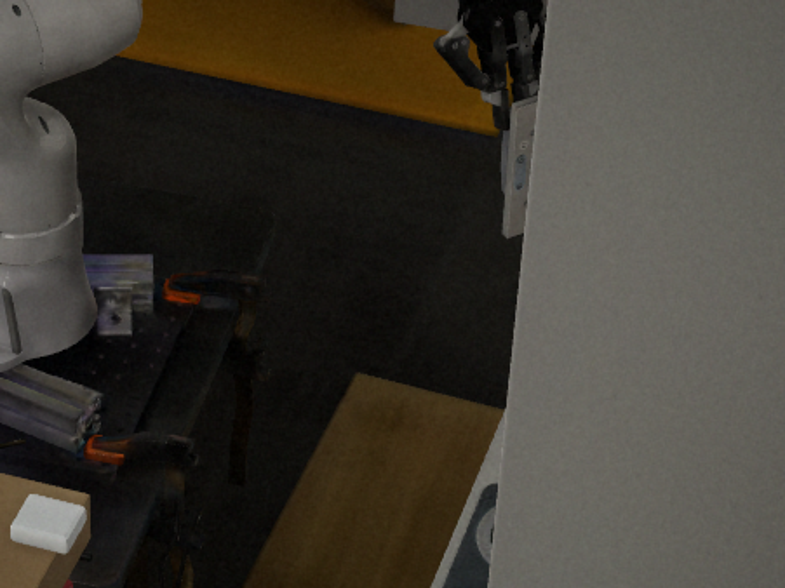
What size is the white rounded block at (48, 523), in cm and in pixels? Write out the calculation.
Physical span ≈ 4.6 cm
Edges: (17, 516), (79, 531)
Span in the image = √((79 − 17)² + (531 − 516)²) = 64 px
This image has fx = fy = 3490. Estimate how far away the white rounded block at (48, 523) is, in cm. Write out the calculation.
Distance from the camera = focal length × physical span ÷ span in the image = 3490 × 4.6 ÷ 64 = 250.8 cm
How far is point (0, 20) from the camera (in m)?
3.175
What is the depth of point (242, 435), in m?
3.678
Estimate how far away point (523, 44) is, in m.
3.145
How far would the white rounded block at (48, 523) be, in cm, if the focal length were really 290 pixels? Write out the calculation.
Distance from the camera = focal length × physical span ÷ span in the image = 290 × 4.6 ÷ 64 = 20.8 cm
